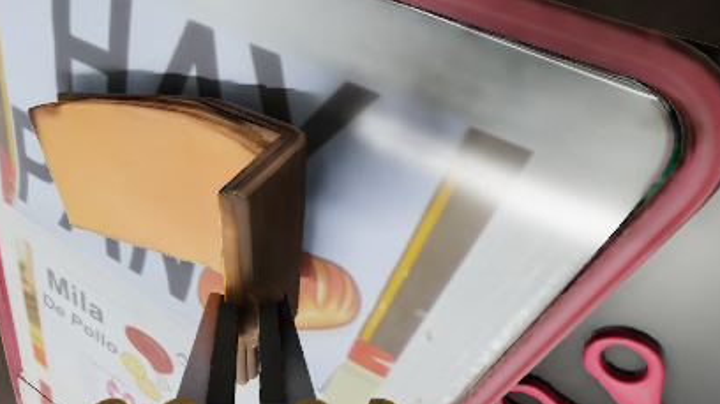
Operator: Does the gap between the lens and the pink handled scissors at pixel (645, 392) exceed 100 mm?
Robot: Yes
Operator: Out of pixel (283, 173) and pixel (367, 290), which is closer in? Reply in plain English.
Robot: Closer: pixel (283, 173)
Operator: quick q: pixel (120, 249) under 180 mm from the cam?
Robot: No
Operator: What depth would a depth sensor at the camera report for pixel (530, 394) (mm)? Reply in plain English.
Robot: 272 mm.
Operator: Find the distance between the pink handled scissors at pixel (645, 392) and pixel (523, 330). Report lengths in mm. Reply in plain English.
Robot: approx 59 mm
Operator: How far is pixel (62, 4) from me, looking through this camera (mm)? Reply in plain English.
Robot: Close to 256 mm.
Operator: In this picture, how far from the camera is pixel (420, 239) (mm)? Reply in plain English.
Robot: 246 mm or so.
